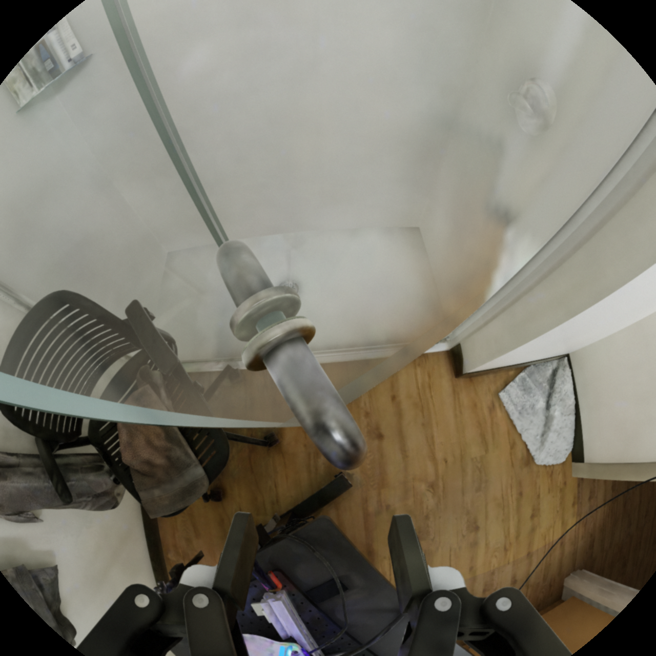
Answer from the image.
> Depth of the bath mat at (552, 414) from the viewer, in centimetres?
109.2 centimetres.
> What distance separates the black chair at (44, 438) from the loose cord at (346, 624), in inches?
34.3 inches.
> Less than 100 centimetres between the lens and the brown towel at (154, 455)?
Yes.
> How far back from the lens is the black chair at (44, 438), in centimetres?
45.7 centimetres.
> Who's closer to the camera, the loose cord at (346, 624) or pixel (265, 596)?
The loose cord at (346, 624).
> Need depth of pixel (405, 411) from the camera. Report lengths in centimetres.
118.7 centimetres.
